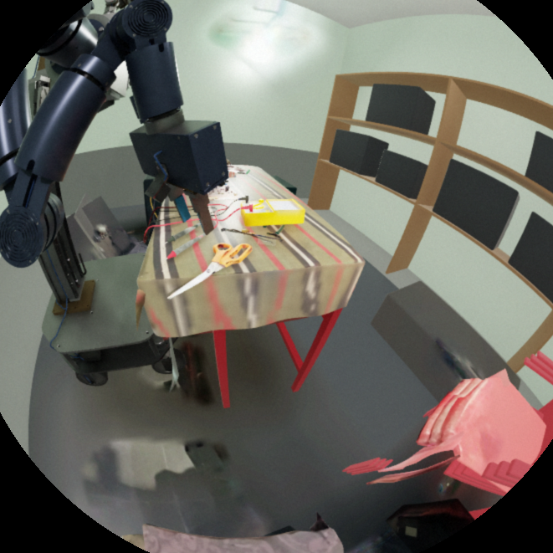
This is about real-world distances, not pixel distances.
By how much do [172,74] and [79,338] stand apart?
2.648 ft

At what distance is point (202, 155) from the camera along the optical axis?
195 mm

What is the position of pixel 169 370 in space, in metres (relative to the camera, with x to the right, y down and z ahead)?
(-0.469, 0.417, 0.845)

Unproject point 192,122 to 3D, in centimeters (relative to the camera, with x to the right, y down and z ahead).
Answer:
(-9.7, -17.2, 19.7)

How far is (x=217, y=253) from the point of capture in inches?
16.43

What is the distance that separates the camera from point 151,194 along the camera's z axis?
240 millimetres

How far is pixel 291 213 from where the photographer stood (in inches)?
21.25

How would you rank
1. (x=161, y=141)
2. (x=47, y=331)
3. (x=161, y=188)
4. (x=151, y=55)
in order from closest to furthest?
(x=151, y=55), (x=161, y=141), (x=161, y=188), (x=47, y=331)

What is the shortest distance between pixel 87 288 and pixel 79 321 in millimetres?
170

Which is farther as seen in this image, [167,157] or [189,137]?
[167,157]

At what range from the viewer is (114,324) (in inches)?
24.61

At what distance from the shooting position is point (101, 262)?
33.34 inches

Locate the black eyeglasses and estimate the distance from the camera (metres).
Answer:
[227,233], 0.476 metres

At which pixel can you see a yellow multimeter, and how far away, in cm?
(268, 212), 52.3 cm

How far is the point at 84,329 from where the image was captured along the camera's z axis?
1.863ft

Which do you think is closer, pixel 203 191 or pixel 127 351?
pixel 203 191

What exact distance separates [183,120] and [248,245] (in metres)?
0.288

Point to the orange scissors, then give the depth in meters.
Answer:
(220, 258), 0.406 meters

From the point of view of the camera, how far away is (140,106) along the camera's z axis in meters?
0.159

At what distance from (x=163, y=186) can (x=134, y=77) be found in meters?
0.144
